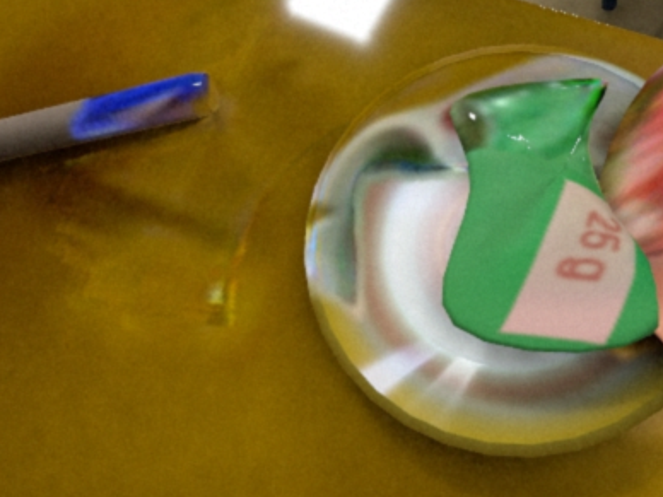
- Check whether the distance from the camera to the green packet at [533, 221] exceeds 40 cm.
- no
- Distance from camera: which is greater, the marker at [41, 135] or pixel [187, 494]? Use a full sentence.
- Checking the marker at [41, 135] against pixel [187, 494], the farther from the camera turns out to be the marker at [41, 135].
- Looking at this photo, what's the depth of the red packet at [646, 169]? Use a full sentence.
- Relative to the camera, the red packet at [646, 169] sits at a depth of 22.0 cm.
